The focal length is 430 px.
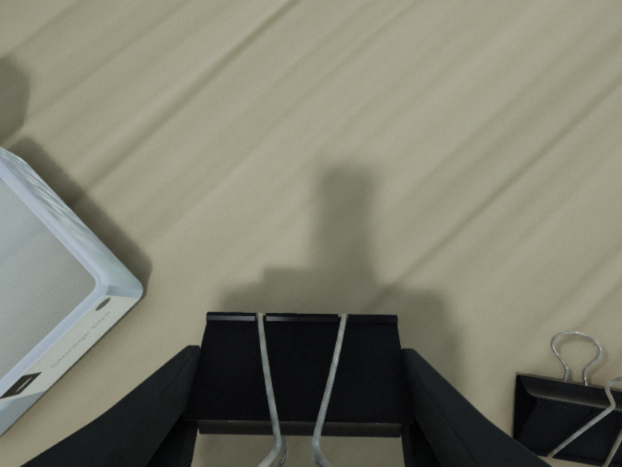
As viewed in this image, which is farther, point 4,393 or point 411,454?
point 4,393

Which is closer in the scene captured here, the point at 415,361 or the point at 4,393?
the point at 415,361

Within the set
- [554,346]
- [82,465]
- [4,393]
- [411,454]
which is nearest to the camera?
[82,465]

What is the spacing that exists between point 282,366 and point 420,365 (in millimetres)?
32

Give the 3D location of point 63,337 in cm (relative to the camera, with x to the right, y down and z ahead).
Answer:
(-9.0, 3.8, 15.5)

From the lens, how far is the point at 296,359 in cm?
10.3

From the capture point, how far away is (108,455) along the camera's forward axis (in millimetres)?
61

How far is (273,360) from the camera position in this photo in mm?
103

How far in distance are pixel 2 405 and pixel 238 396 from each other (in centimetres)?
12.0

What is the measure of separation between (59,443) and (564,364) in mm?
189

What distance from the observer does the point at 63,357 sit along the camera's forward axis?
0.17 m

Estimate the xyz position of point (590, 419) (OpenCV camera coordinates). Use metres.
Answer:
(0.106, 0.070, 0.162)

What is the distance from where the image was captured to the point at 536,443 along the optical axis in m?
0.17

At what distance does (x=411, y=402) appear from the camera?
9.3cm

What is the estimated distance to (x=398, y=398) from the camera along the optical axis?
0.10 metres

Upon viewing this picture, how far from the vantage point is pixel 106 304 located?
0.16 meters

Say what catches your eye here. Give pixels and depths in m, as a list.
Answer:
- black binder clip [344,397]: 0.095 m

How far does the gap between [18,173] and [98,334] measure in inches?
2.92
